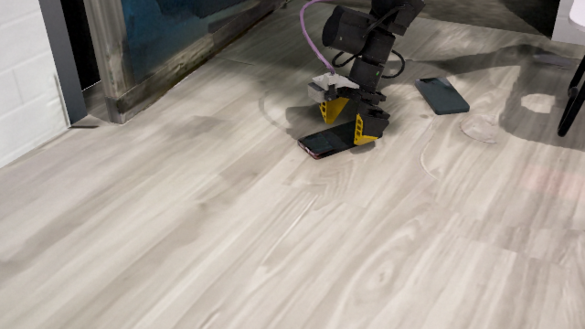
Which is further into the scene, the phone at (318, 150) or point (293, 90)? Point (293, 90)
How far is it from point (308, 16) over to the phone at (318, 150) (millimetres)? Roughly 751 millimeters
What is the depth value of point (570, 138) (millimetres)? Roughly 1132 millimeters
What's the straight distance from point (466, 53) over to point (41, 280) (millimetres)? Roughly 1104 millimeters
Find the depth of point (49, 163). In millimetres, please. Roughly 1101 millimeters
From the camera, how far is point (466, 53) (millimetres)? Roughly 1482 millimeters
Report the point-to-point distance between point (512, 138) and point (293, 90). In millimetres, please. Roughly 474 millimeters
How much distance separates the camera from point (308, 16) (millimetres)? Roughly 1733 millimeters
